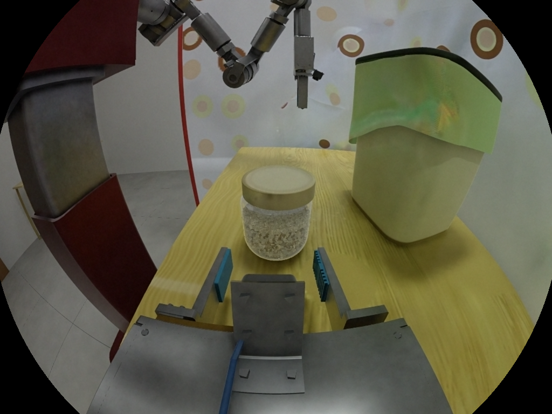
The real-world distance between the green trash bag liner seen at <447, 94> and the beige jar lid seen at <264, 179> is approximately nine inches.
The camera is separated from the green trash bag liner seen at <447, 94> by five inches.
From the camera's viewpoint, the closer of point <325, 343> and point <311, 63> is point <325, 343>.
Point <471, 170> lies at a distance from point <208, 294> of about fifteen inches.
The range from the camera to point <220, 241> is eleven inches.
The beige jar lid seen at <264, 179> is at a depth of eight inches.
